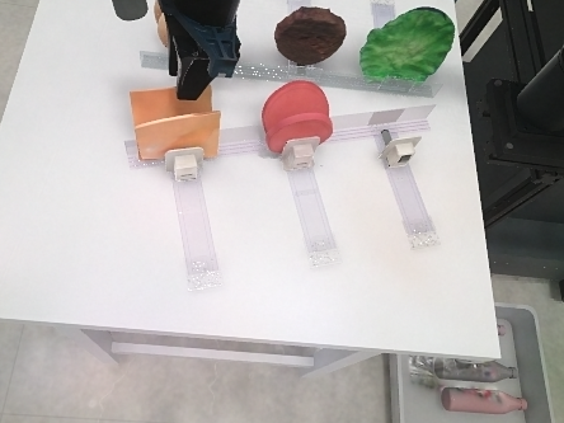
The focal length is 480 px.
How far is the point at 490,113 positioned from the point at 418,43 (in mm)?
151

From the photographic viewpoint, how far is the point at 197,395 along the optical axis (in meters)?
1.16

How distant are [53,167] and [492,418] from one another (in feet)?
4.05

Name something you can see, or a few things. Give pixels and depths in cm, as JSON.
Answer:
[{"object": "clear rack", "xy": [241, 139], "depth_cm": 59.3}, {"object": "dark brown meat patty", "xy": [296, 37], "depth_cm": 60.5}, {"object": "bottle", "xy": [507, 404], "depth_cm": 123.0}, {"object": "green lettuce", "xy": [409, 48], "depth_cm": 64.3}, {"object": "red tomato slice", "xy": [275, 141], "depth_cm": 55.2}, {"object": "orange cheese slice", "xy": [165, 137], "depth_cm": 50.7}]

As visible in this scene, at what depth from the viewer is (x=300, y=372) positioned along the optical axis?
1215 mm

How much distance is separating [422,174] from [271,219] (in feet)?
0.69

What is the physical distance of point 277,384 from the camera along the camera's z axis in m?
1.21

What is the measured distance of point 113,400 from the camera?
1124mm

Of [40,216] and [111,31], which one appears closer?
[40,216]

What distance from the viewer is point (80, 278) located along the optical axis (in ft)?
1.63

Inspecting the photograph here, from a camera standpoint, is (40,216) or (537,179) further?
(537,179)

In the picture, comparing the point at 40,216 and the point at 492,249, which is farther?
the point at 492,249

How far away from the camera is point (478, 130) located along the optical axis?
1.20 metres

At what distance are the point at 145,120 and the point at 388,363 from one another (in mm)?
1005

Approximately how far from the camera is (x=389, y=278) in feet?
1.83

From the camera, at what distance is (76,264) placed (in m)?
0.50

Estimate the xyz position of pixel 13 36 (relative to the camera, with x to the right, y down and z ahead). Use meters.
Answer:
(-0.831, -0.541, 1.483)

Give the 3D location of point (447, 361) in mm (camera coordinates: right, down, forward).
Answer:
(425, 386, 1251)
